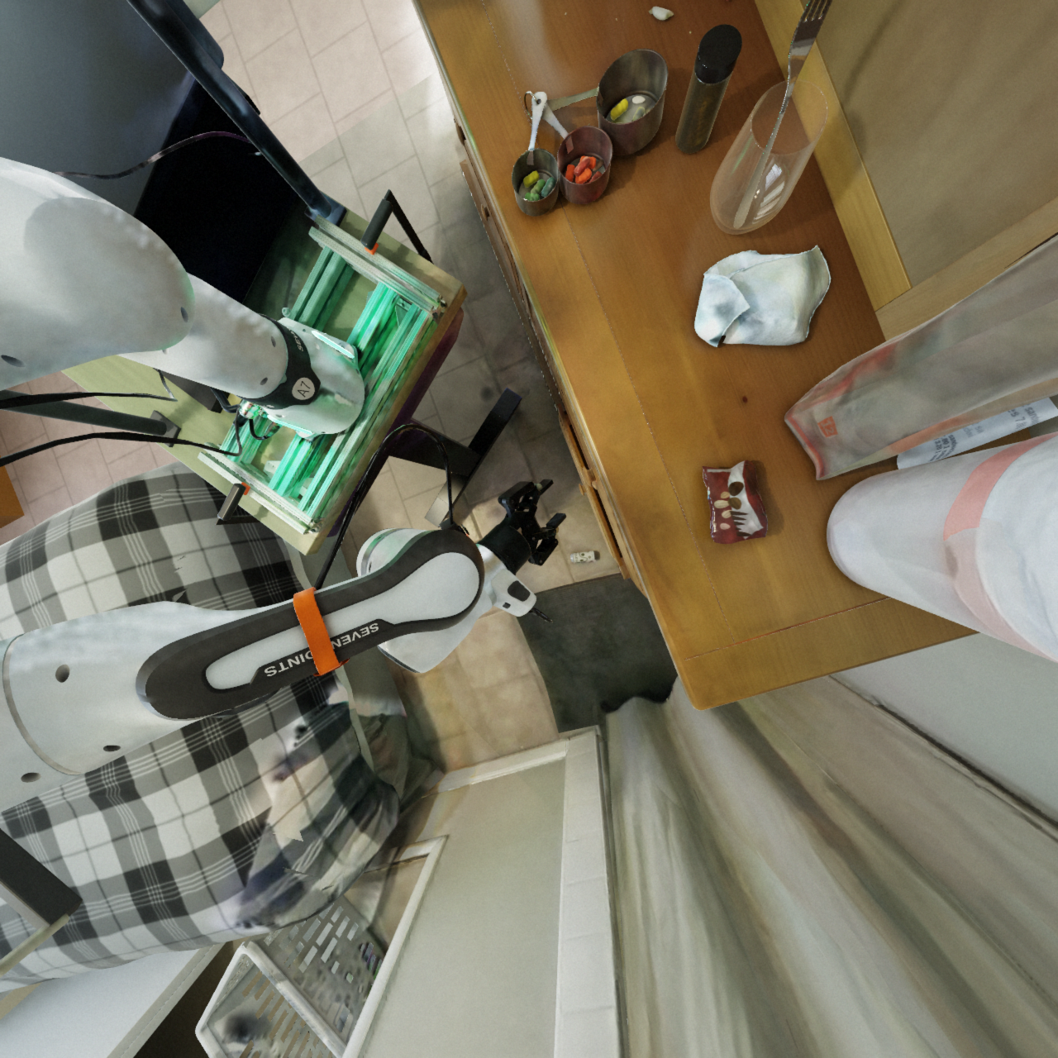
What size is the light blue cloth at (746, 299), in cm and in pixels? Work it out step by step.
Real span ~ 16.2 cm
Endpoints: (698, 303), (825, 293)
Span in pixels = sqrt((825 - 698)**2 + (303 - 293)**2) = 127 px
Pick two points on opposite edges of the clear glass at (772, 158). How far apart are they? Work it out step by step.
Real span ~ 8.0 cm
Endpoints: (735, 139), (801, 174)
Span in pixels = sqrt((801 - 735)**2 + (174 - 139)**2) = 75 px
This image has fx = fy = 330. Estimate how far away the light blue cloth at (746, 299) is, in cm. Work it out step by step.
Depth = focal length * real span / span in pixels = 330 * 16.2 / 127 = 42.1 cm
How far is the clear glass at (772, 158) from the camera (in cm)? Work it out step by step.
Depth = focal length * real span / span in pixels = 330 * 8.0 / 75 = 35.2 cm
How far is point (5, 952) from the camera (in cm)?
89.4
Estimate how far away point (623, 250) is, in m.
0.45
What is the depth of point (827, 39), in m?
0.36
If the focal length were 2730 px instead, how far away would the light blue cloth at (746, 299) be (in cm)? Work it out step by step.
Depth = focal length * real span / span in pixels = 2730 * 16.2 / 127 = 348.2 cm
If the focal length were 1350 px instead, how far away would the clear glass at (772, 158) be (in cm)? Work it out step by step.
Depth = focal length * real span / span in pixels = 1350 * 8.0 / 75 = 144.0 cm
